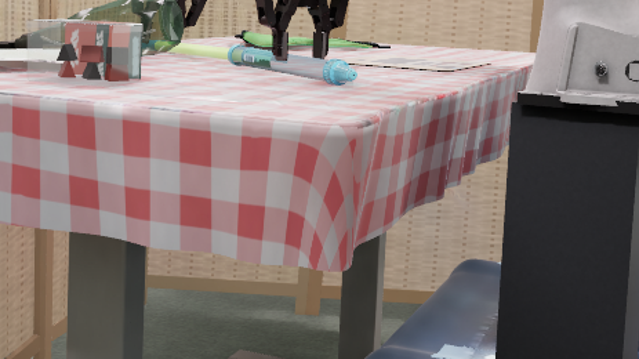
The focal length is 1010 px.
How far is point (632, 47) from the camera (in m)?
1.094
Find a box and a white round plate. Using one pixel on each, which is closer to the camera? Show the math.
Box: pixel (72, 51), depth: about 110.4 cm
White round plate: pixel (3, 54), depth: about 137.0 cm
Compare the depths: 110.4 < 137.0
Closer: box
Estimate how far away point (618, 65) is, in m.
1.100
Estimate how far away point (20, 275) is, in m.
2.117
